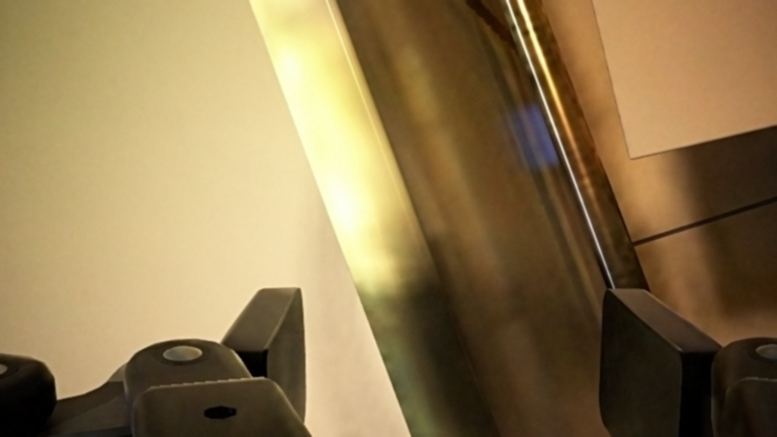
Left or right: which way must the jaws travel to line up with the point at (139,296)?
A) left
B) right
A
From the wrist camera view, how far is the point at (510,360) from the fingertips?
A) 1.7in
B) 2.5in
B
Relative to my fingertips, how far to the side is the point at (71,339)?
A) left: 7.0in
B) right: 7.0in
A
